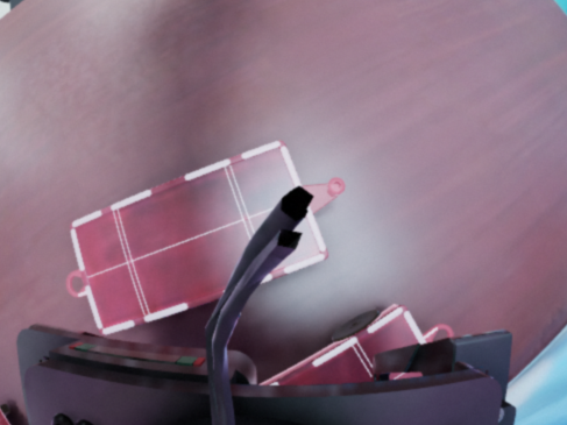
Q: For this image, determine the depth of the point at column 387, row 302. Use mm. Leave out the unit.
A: 234
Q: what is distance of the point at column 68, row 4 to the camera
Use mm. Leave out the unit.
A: 278
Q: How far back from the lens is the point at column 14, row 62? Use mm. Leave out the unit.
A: 268
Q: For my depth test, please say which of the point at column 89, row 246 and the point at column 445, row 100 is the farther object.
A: point at column 445, row 100
